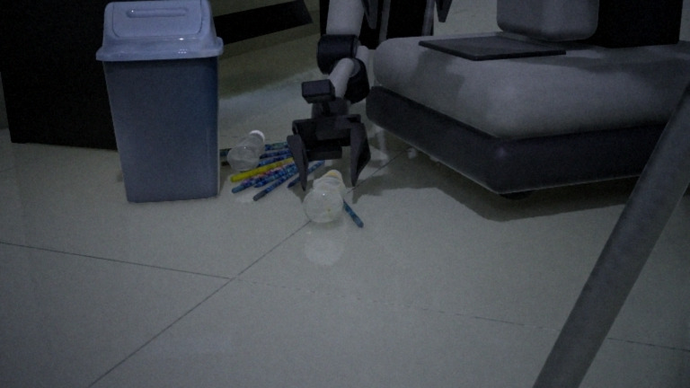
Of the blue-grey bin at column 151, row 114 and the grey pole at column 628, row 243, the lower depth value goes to the grey pole.
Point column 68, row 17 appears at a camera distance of 1.4 m.
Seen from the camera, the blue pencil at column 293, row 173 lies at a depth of 1.3 m.
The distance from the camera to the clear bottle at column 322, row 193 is 1.1 m.
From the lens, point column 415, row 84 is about 1.3 m away.
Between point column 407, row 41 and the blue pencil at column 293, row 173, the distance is 0.3 m.
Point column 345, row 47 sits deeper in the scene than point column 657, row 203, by 0.9 m.
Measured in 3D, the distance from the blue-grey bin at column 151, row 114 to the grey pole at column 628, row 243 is 0.9 m.
